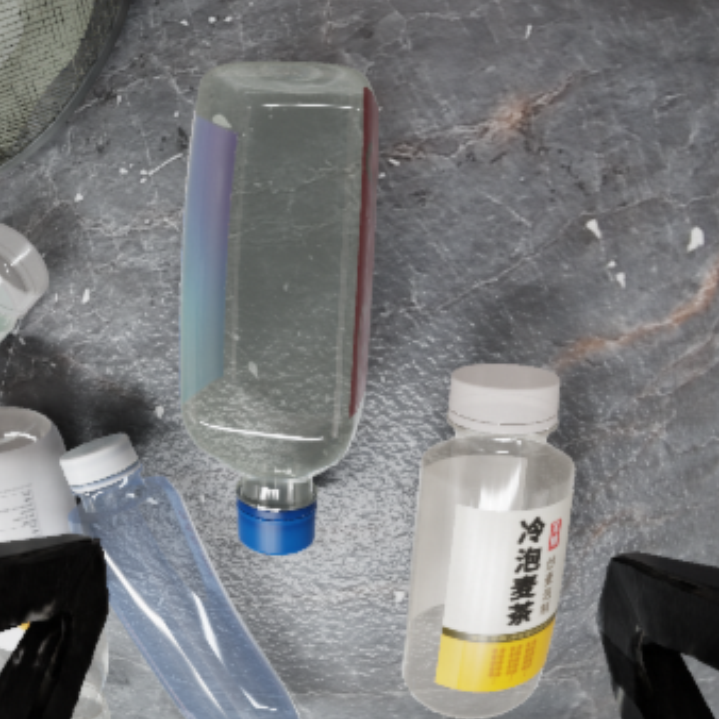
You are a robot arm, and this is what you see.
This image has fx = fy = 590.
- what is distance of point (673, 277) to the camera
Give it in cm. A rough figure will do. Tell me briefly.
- 22 centimeters, roughly.
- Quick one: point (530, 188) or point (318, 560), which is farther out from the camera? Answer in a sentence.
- Point (318, 560) is deeper.
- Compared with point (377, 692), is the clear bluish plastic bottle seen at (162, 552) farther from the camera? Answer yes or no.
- no
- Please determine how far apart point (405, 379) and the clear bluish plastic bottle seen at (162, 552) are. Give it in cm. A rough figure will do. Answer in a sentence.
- It comes to 12 centimeters.
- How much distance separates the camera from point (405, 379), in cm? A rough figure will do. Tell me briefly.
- 24 centimeters.
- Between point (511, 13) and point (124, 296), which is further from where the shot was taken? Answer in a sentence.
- Point (124, 296) is further away.
